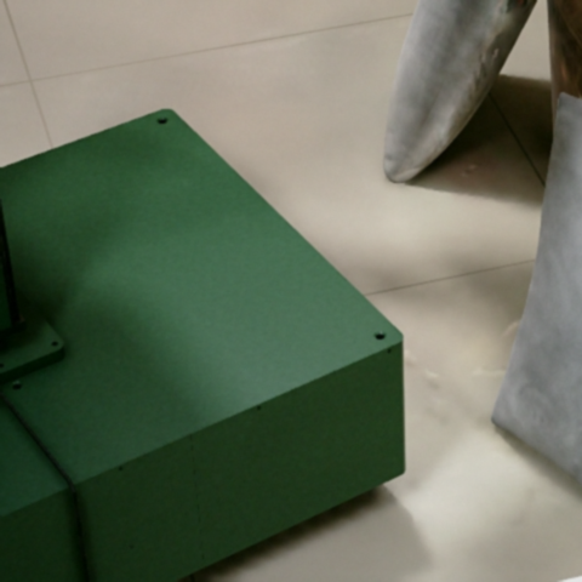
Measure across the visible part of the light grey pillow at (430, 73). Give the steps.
Real size ≈ 12.5 cm
Endpoints: (399, 57), (482, 100)
Size in the image = √((482 - 399)² + (100 - 57)²) = 93 px
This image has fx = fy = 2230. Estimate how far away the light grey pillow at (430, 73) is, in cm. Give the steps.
Depth = focal length × real size / size in the image = 2230 × 12.5 / 93 = 299.7 cm
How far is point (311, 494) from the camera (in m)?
2.348
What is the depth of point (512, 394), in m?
2.500
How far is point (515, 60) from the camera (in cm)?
315.0
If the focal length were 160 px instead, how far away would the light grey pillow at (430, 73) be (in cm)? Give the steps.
Depth = focal length × real size / size in the image = 160 × 12.5 / 93 = 21.5 cm
